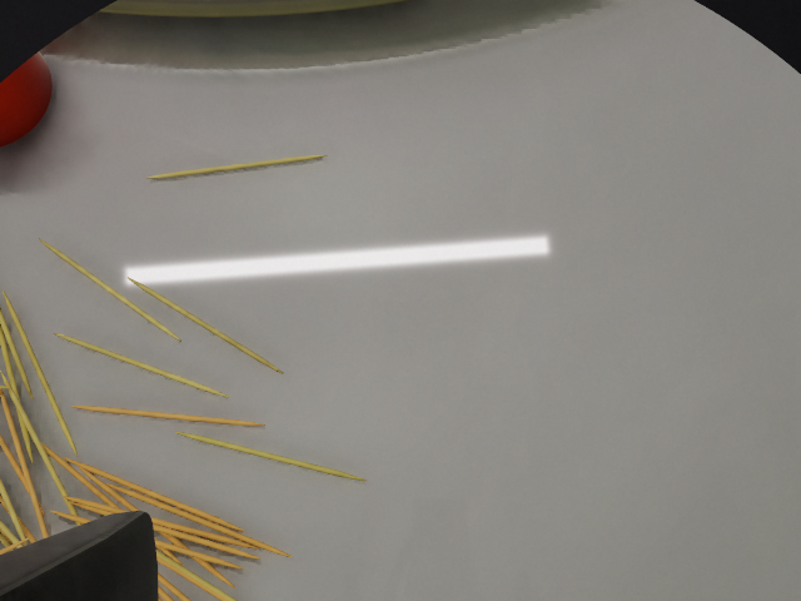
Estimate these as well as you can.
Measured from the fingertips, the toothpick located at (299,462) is 183 millimetres away.
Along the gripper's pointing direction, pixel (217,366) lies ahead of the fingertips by 182 millimetres.
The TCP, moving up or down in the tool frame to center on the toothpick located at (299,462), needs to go 77 millimetres down.
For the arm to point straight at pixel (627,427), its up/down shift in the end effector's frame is 68 millimetres down.
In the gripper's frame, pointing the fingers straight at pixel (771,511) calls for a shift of 102 millimetres right and 88 millimetres down.
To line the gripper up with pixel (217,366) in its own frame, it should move 68 millimetres left and 54 millimetres down.
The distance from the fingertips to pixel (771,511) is 203 millimetres.
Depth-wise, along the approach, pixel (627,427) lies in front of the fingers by 168 millimetres.
